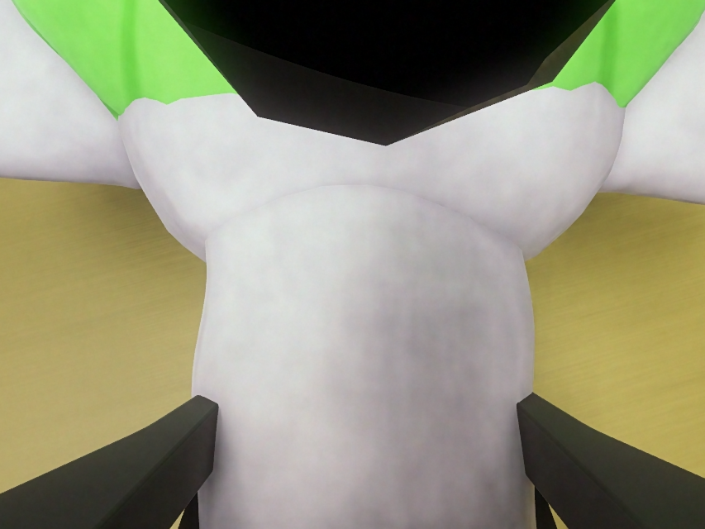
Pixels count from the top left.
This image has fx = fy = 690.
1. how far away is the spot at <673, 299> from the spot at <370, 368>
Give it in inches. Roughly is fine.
It comes to 11 inches.
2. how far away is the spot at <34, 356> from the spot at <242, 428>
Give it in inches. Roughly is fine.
It comes to 10 inches.
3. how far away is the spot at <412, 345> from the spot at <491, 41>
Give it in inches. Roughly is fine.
It comes to 3 inches.
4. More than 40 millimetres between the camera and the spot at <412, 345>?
Yes.
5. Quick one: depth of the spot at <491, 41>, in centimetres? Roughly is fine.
2 centimetres or so.
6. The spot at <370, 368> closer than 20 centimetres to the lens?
Yes.
